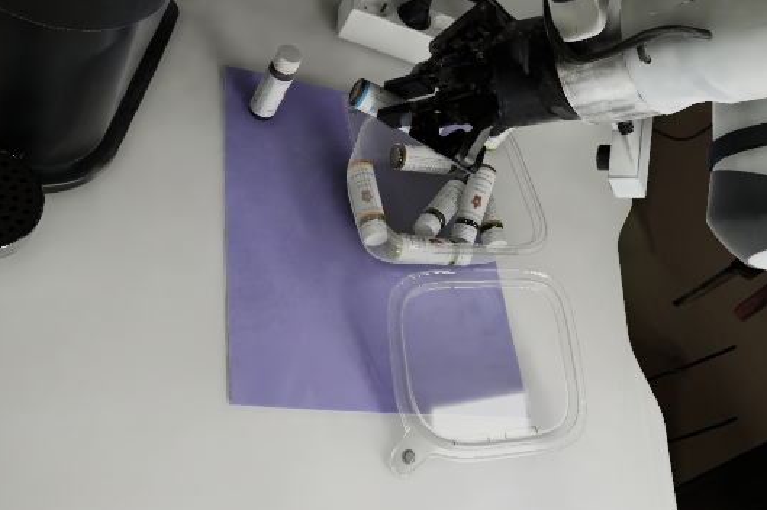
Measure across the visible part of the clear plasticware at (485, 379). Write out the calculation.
Physical size ≈ 15.5 cm
Edge pixels: (482, 268), (488, 460)
Size in the image = √((488 − 482)² + (460 − 268)²) = 192 px
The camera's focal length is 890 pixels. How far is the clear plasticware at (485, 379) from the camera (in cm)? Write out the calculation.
Distance from the camera = focal length × physical size ÷ size in the image = 890 × 15.5 ÷ 192 = 71.8 cm
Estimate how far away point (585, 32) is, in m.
0.54
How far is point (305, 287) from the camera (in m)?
0.72
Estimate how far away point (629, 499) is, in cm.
75.4
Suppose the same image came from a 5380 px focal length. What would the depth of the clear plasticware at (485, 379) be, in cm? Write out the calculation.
Distance from the camera = focal length × physical size ÷ size in the image = 5380 × 15.5 ÷ 192 = 434.3 cm
